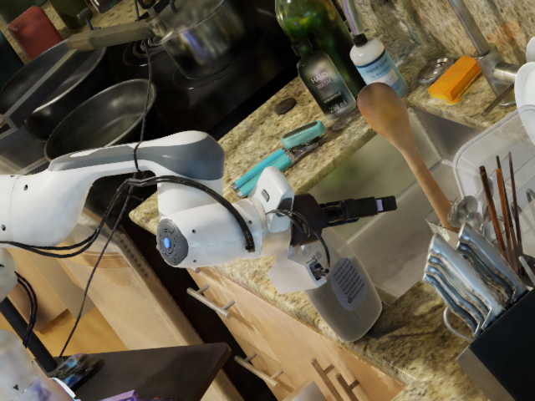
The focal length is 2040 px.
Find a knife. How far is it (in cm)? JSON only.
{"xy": [451, 262], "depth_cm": 269.9}
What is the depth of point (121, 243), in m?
4.080
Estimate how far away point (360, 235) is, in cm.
381.6
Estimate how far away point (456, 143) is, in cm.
374.6
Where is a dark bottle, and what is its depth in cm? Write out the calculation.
Location: (312, 73)
Opposite edges: (308, 57), (344, 114)
Apparent size = √((344 - 308)² + (114 - 57)²) = 67 px
Actual size ≈ 13.5 cm
Depth = focal length × actual size / apparent size = 2040 × 13.5 / 67 = 411.0 cm
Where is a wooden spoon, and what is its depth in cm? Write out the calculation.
Location: (379, 107)
Opposite edges: (366, 85), (450, 203)
Apparent size = √((450 - 366)² + (203 - 85)²) = 145 px
Actual size ≈ 22.2 cm
Depth = focal length × actual size / apparent size = 2040 × 22.2 / 145 = 312.3 cm
